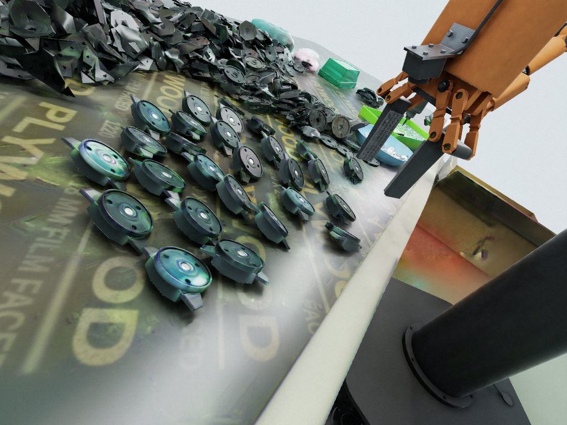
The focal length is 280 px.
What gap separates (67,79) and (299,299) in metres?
0.38

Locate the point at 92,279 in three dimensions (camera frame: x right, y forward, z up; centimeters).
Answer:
(-12.7, 18.7, -4.5)

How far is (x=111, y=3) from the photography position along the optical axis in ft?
1.84

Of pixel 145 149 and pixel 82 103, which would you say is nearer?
pixel 145 149

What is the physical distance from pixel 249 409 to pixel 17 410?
0.11m

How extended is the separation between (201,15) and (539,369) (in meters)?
2.19

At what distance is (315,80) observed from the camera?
0.94m

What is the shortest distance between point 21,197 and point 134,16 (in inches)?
15.11

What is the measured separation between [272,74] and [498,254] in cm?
101.5

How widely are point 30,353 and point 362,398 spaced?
565mm

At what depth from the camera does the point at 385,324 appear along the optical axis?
709 mm

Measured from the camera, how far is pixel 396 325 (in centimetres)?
72.3

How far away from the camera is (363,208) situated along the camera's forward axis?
0.42 m

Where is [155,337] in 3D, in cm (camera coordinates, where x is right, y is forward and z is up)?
(-8.1, 17.8, -7.9)

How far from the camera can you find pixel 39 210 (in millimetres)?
207

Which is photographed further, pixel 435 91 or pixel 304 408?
pixel 435 91

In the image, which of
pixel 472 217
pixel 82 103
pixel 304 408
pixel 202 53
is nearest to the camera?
pixel 304 408

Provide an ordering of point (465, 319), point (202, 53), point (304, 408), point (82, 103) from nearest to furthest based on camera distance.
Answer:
point (304, 408) → point (82, 103) → point (202, 53) → point (465, 319)

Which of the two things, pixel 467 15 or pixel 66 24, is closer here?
pixel 467 15

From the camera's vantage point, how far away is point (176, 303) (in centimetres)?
19.9

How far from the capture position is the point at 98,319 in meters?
0.17

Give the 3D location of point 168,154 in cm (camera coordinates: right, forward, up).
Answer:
(-13.0, 31.8, 6.5)

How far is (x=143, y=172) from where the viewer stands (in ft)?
0.83
